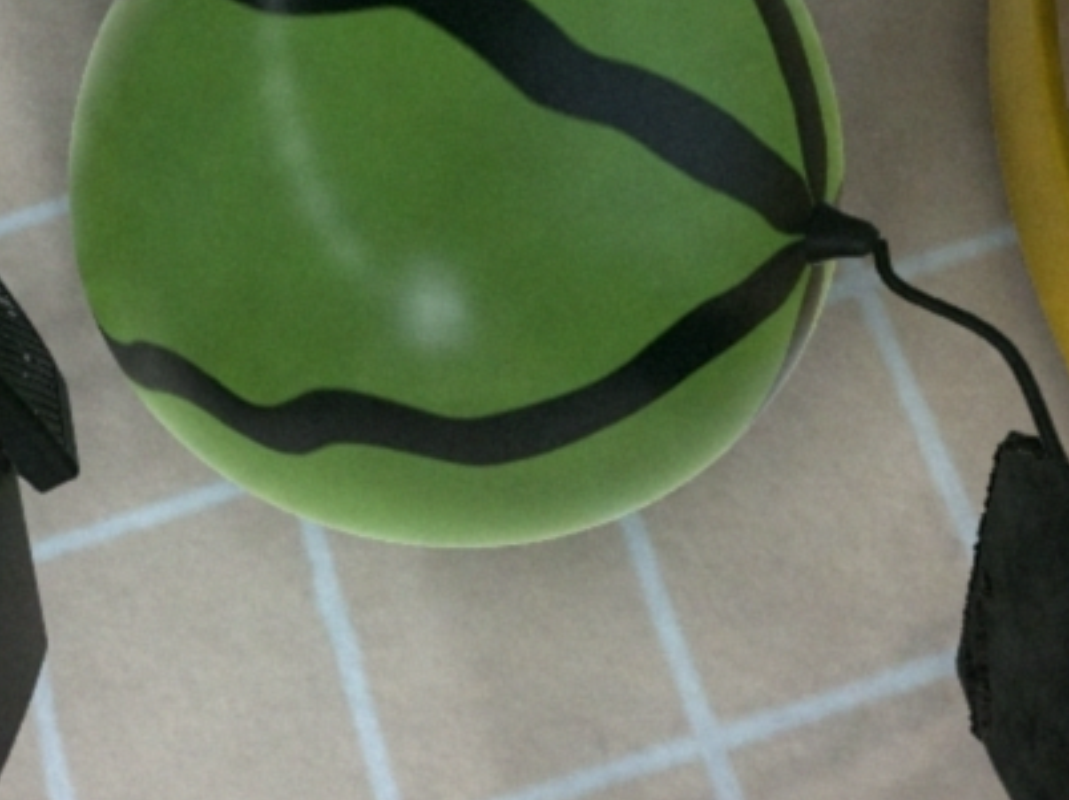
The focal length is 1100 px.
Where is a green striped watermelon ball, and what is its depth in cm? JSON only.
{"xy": [607, 131], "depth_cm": 7.7}
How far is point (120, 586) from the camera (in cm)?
14.3
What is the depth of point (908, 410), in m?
0.139
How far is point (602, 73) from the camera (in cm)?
7.7
